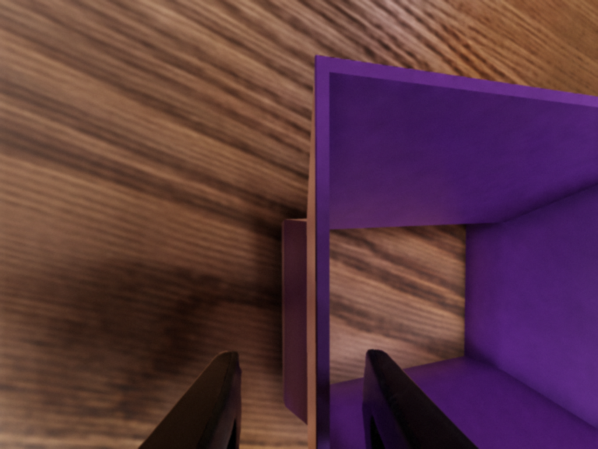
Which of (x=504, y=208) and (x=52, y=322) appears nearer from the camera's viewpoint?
(x=52, y=322)

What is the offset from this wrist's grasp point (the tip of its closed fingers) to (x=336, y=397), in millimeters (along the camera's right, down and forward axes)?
(11, 23, 55)

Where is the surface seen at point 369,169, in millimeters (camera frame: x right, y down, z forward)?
(16, -12, 109)

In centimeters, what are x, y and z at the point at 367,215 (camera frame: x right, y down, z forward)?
(1.9, -0.2, 13.6)

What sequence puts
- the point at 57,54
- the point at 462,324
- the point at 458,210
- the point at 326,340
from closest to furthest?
1. the point at 326,340
2. the point at 57,54
3. the point at 458,210
4. the point at 462,324

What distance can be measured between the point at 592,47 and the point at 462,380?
0.161m

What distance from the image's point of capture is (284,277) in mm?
149

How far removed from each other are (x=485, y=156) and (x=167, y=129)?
8.3 centimetres

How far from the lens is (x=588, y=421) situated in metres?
0.161

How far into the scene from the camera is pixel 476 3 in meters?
0.187

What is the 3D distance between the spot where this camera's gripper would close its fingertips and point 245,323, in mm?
55

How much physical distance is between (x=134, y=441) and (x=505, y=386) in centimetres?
12.0

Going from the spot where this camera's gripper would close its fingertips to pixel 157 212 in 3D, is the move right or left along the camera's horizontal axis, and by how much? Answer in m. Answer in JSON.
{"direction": "left", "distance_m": 0.039}

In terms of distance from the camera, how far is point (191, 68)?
0.138 m

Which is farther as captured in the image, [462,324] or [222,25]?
[462,324]

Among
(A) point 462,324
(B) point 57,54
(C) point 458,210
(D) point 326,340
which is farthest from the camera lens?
(A) point 462,324

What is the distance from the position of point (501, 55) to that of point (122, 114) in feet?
0.480

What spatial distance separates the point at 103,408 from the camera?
13.1 cm

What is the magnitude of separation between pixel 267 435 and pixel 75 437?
0.056 meters

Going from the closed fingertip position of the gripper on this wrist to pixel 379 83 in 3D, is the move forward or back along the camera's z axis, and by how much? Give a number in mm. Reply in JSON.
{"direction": "back", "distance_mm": 17}

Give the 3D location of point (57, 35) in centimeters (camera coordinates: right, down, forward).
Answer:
(-6.0, -4.7, 12.2)

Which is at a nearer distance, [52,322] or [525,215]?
[52,322]

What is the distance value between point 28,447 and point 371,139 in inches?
4.41

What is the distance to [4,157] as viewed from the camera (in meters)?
0.118

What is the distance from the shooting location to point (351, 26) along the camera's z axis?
0.161 metres

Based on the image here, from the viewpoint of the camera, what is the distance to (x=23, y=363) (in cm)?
12.2

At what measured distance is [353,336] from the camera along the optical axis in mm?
168
